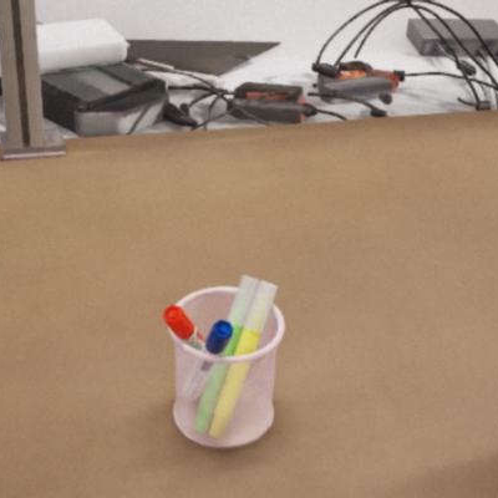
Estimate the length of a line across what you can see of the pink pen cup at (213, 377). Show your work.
Real span ≈ 7.7 cm
Opposite edges: (175, 380), (273, 374)
Span in the image = √((273 - 175)² + (380 - 374)²) = 98 px
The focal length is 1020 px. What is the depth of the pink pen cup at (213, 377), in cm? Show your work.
Distance from the camera = focal length · real span / span in the image = 1020 · 7.7 / 98 = 80.1 cm
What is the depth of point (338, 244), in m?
1.06
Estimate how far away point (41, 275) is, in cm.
96.9
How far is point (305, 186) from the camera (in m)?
1.15
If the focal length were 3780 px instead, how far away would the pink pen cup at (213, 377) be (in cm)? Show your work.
Distance from the camera = focal length · real span / span in the image = 3780 · 7.7 / 98 = 297.0 cm
